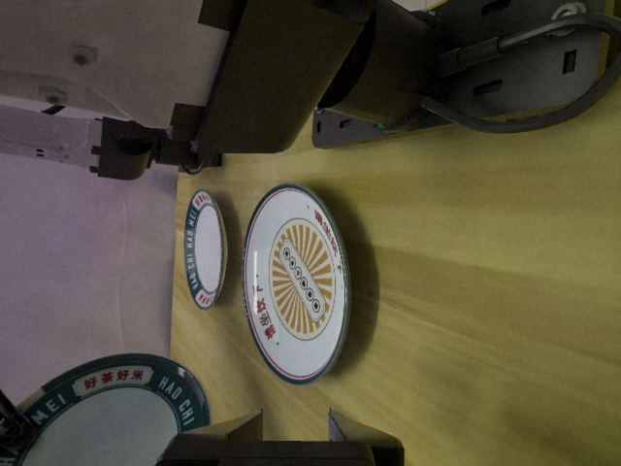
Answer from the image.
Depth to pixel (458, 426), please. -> 20.4 cm
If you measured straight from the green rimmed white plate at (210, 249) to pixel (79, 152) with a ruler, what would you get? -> 22.4 cm
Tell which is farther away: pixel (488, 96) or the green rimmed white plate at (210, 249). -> the green rimmed white plate at (210, 249)
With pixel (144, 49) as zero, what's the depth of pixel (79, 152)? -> 37.1 cm
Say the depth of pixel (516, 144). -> 17.8 cm
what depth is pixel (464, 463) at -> 20.1 cm
